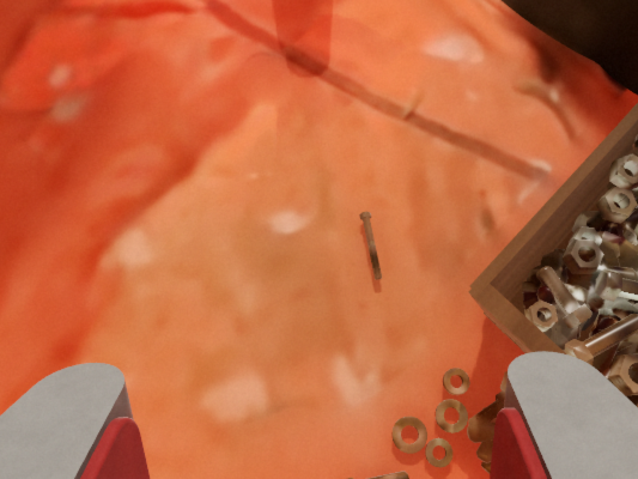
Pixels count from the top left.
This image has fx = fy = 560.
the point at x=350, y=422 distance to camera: 20.9 cm
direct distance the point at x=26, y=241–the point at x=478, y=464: 19.9 cm
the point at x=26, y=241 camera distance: 23.6 cm
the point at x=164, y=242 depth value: 23.5 cm
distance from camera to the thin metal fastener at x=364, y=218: 22.9 cm
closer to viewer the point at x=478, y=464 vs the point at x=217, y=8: the point at x=478, y=464
